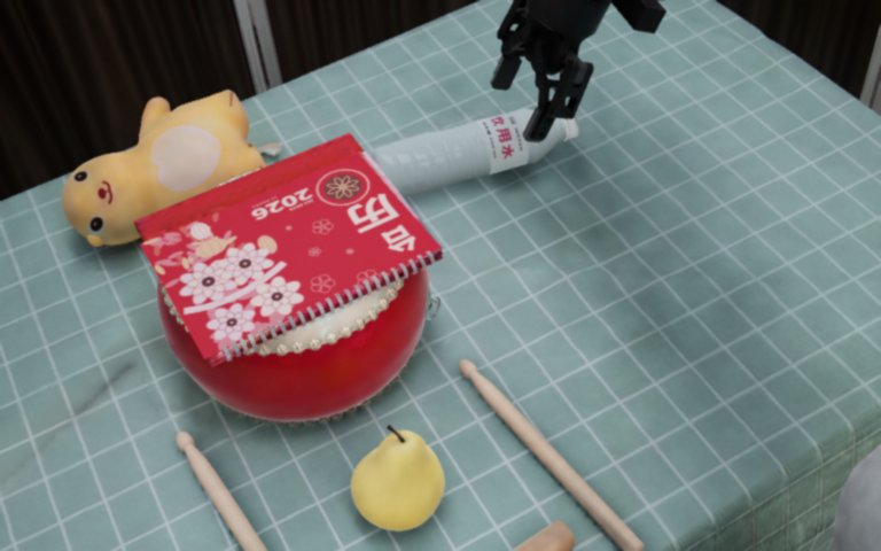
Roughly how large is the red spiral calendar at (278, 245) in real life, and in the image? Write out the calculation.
Physical size ≈ 21.4 cm
Opposite edges: (170, 296), (396, 190)
Size in the image = √((396 - 170)² + (296 - 190)²) = 250 px
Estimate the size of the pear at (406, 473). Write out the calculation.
Physical size ≈ 7.7 cm
Opposite edges: (369, 522), (428, 446)
Size in the image = √((428 - 369)² + (522 - 446)²) = 96 px
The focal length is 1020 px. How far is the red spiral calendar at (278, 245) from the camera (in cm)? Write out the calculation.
Distance from the camera = focal length × physical size / size in the image = 1020 × 21.4 / 250 = 87.3 cm
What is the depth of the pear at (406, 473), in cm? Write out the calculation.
Distance from the camera = focal length × physical size / size in the image = 1020 × 7.7 / 96 = 81.8 cm
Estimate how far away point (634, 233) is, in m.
1.05
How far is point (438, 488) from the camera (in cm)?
82.7
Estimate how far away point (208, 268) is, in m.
0.85
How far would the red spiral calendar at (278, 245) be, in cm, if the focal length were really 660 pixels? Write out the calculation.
Distance from the camera = focal length × physical size / size in the image = 660 × 21.4 / 250 = 56.5 cm
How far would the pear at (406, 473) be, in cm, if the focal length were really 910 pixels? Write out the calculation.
Distance from the camera = focal length × physical size / size in the image = 910 × 7.7 / 96 = 73.0 cm
